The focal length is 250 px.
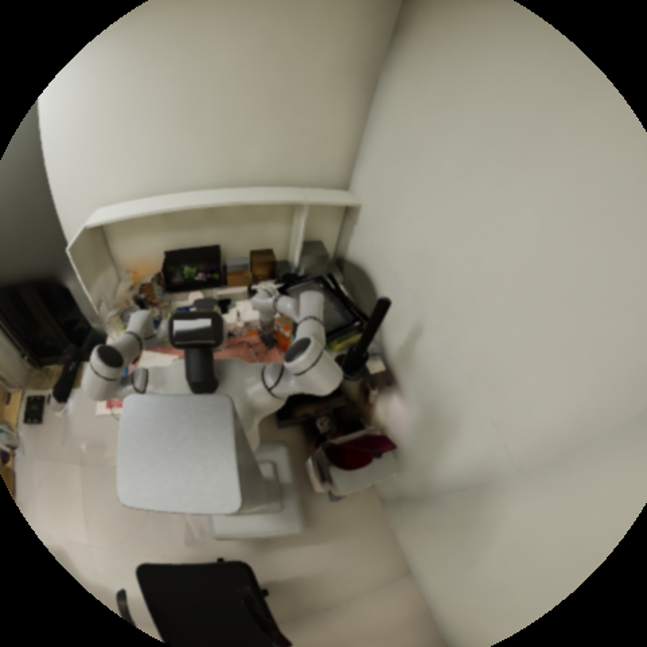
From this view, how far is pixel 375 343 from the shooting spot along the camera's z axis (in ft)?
4.02

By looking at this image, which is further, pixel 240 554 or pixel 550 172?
pixel 240 554

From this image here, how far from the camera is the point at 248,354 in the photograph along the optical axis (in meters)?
1.08

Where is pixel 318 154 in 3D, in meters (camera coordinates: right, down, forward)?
(-0.032, -0.834, 1.050)

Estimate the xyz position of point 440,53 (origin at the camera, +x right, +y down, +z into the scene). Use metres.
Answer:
(0.404, -0.953, 0.442)

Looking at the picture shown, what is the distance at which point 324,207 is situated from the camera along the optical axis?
1287 millimetres

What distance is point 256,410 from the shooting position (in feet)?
1.64

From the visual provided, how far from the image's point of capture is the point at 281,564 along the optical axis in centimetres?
100.1

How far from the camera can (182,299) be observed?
47.27 inches

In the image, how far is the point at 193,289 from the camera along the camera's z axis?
3.915 ft

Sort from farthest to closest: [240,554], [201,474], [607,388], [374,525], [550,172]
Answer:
[374,525] > [240,554] > [550,172] > [607,388] > [201,474]

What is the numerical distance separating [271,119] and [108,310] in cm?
120.3

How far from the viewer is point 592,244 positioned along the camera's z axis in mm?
293

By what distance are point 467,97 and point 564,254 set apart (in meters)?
0.56

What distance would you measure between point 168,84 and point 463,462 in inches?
73.93

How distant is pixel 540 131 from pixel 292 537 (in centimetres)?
206.6

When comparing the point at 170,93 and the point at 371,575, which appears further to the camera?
the point at 371,575
